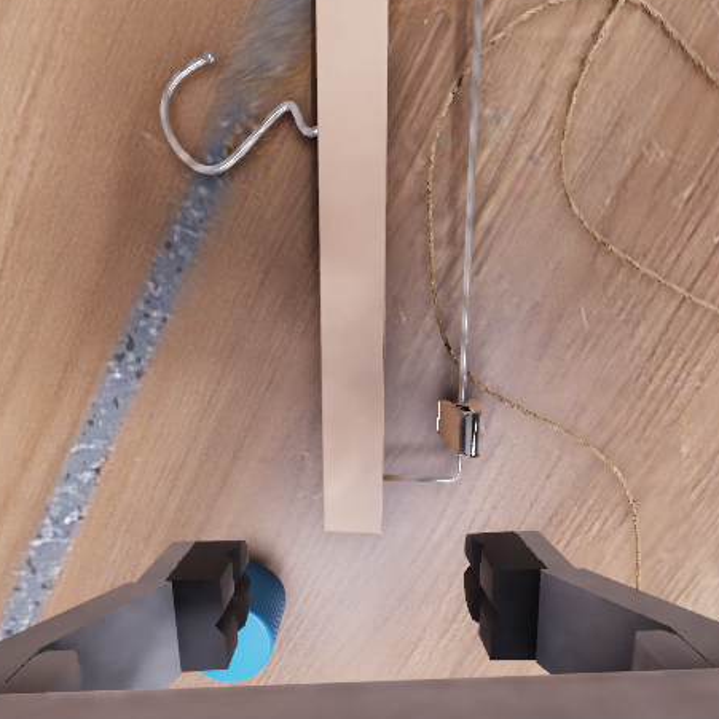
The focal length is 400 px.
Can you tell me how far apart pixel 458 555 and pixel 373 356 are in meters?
0.117

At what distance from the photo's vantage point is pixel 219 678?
16.7 cm

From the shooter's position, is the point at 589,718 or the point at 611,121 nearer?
the point at 589,718

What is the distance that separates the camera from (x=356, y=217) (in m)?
0.174

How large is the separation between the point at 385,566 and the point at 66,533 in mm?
167

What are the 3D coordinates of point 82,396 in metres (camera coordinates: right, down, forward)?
(-0.135, 0.020, 0.194)

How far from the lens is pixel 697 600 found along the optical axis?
202 millimetres

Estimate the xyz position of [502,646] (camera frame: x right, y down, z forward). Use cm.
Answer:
(2.6, 5.2, 6.5)

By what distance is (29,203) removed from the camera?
191 millimetres

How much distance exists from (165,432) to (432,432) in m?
0.133

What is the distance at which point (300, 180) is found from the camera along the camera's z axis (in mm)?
192

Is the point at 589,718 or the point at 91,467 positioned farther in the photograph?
the point at 91,467

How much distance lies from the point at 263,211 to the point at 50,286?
10.5 cm

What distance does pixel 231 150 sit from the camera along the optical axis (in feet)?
0.626

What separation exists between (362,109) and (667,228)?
147 mm

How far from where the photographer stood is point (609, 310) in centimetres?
19.5

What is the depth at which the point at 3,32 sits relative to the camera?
0.617 feet

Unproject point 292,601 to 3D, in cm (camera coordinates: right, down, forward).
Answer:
(-3.6, 13.2, 20.0)

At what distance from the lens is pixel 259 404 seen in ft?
0.641
